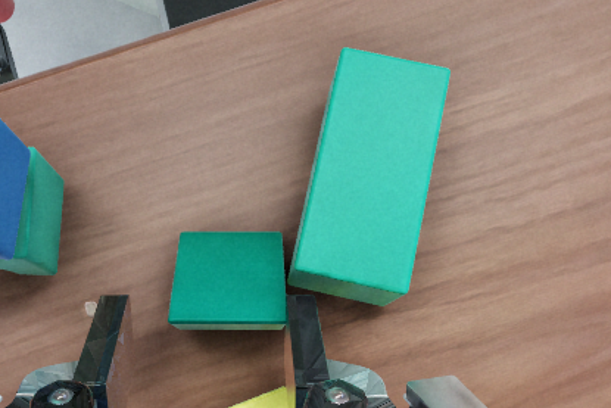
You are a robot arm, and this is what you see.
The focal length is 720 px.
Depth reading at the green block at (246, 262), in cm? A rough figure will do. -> About 19 cm.
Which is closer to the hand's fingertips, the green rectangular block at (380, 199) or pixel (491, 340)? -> The green rectangular block at (380, 199).
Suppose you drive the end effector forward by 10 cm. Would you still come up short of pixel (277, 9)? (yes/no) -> No.
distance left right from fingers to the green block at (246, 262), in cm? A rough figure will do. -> Right by 1 cm.
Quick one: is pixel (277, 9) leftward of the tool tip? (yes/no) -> No.
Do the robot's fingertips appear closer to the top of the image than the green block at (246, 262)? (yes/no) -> No.
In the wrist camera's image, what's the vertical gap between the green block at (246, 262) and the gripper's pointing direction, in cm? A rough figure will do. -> Up by 1 cm.
